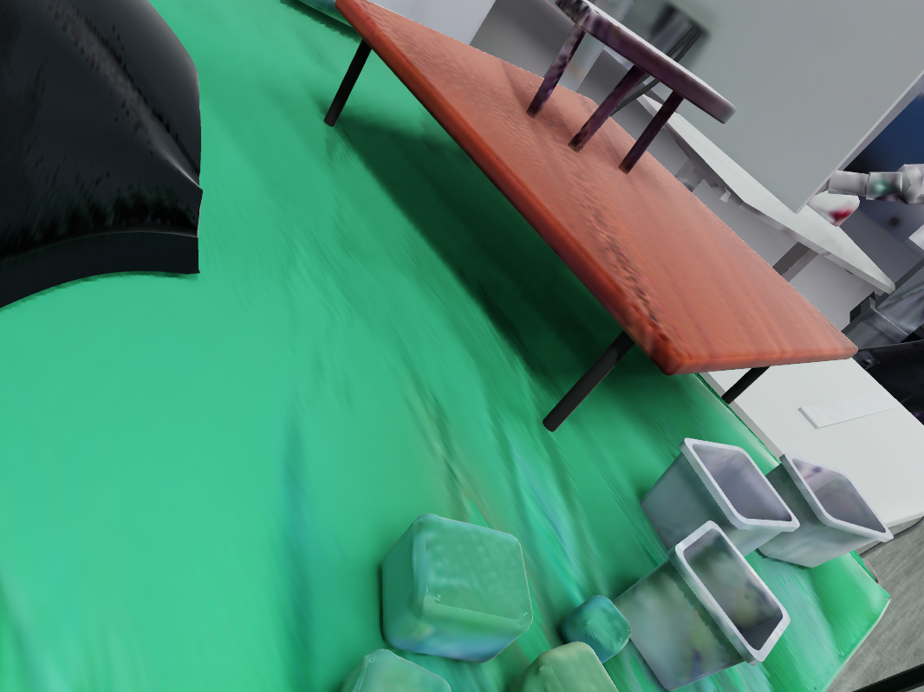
**closest to cam between the small tub @ (687, 629) and the green block @ (465, 594)?**
The green block

**How wide is the green block @ (465, 594), for grasping purposes? Report lengths in inches.**
2.0 inches

**What gripper opening do I need for the small tub @ (687, 629)? Report lengths in inches.**
2.3 inches

